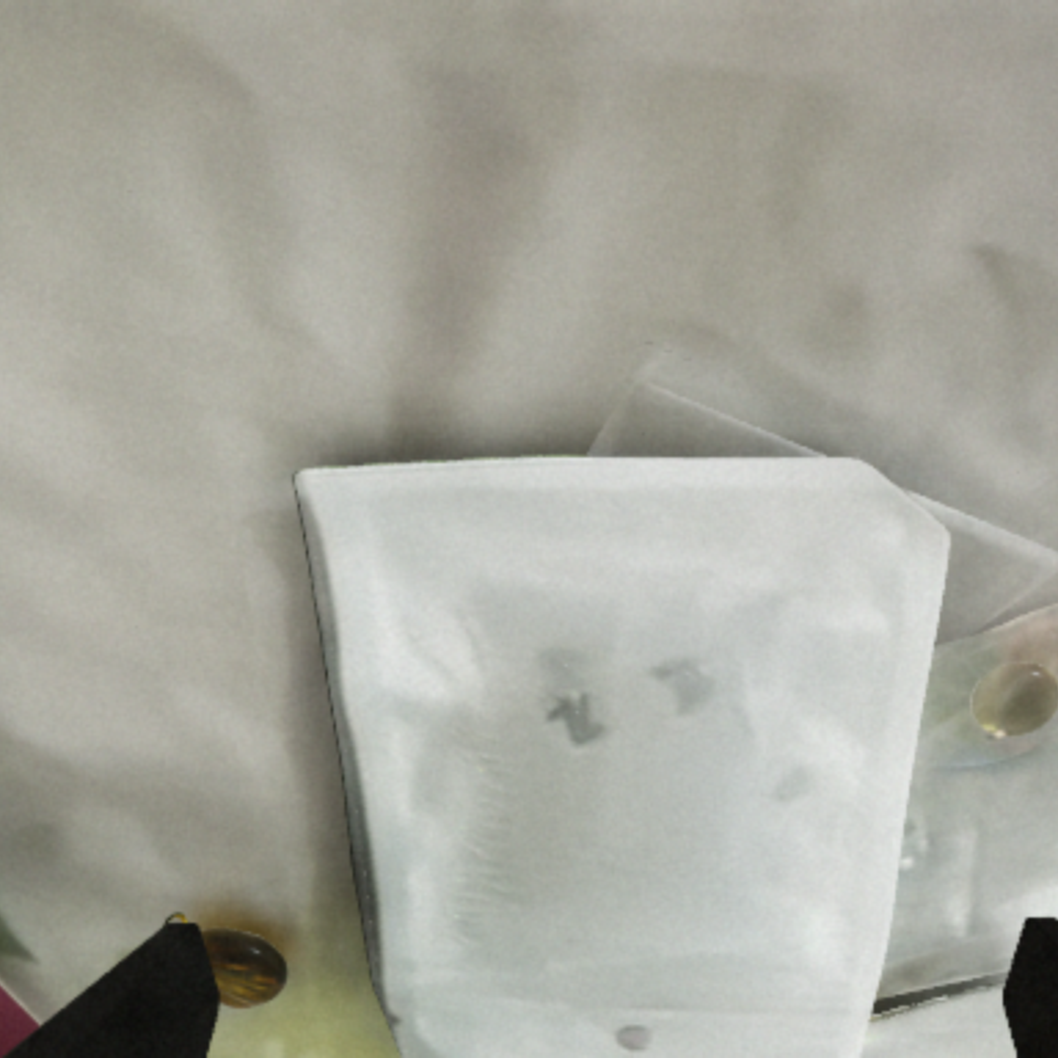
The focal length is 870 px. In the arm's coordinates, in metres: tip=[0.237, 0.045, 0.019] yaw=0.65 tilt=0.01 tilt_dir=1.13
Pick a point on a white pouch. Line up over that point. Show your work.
White pouch: pixel (668, 717)
Spot straight below the gripper: (605, 805)
Offset right in the image ≈ 0.007 m
Offset up in the image ≈ 0.015 m
Image right, in the arm's axes = (cos(yaw), sin(yaw)) = (cos(0.65), sin(0.65)) = (0.796, 0.605)
Image up, in the arm's axes = (-sin(yaw), cos(yaw)) = (-0.605, 0.796)
Move = offset right × image right + offset up × image up = 0.007 × (0.796, 0.605) + 0.015 × (-0.605, 0.796) = (-0.004, 0.016) m
Target = tip + move = (0.237, 0.045) + (-0.004, 0.016) = (0.233, 0.061) m
Length of the move = √((-0.004)² + 0.016²) = 0.016 m
Lined up before the move (within 0.02 m)? 0.016 < 0.02, so yes
